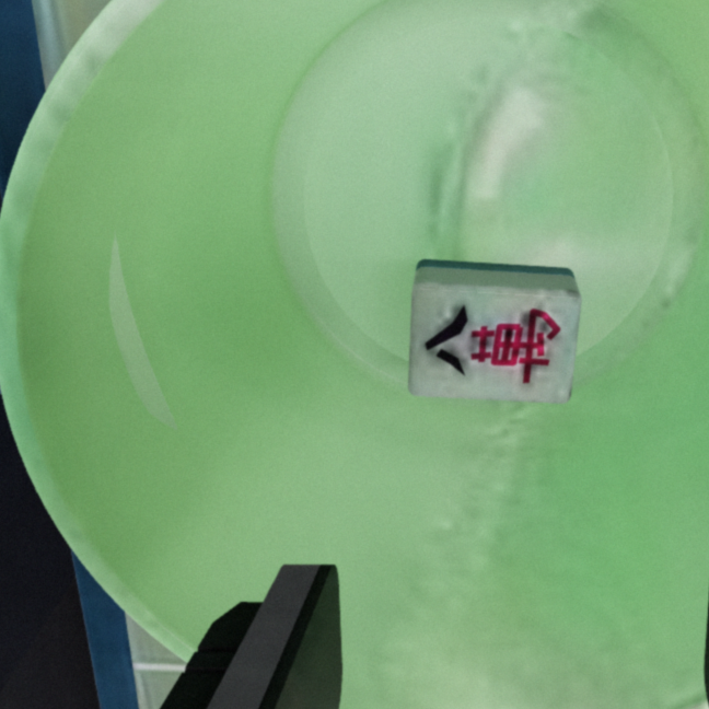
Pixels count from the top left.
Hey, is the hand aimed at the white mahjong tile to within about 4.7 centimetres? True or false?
True
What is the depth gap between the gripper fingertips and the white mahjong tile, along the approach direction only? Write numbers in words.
Eleven centimetres
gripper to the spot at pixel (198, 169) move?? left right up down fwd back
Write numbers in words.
Left: six centimetres, then up: six centimetres, then forward: seven centimetres
